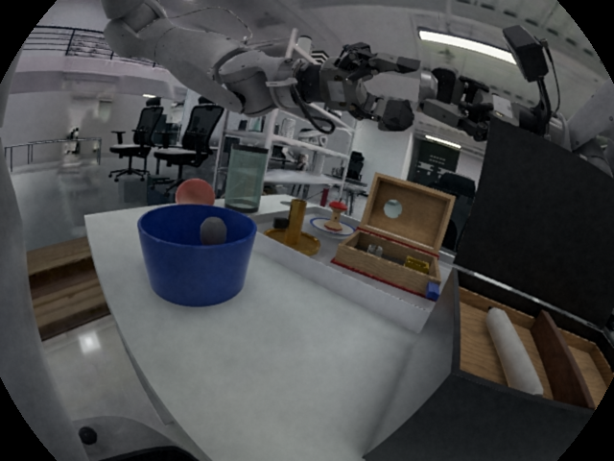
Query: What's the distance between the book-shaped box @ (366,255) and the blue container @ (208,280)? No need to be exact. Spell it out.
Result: twenty-one centimetres
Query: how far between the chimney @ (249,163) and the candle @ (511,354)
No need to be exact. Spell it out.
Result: forty-nine centimetres
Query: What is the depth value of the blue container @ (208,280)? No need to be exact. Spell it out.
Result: nineteen centimetres
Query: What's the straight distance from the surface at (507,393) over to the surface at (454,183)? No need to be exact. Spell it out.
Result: two hundred sixteen centimetres
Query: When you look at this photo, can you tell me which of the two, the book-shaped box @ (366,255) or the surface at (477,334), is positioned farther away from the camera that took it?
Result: the book-shaped box @ (366,255)
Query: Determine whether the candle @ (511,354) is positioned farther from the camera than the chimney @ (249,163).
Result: nope
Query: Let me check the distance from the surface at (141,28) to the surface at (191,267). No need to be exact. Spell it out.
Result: forty-six centimetres
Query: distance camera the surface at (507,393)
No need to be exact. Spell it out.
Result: five centimetres
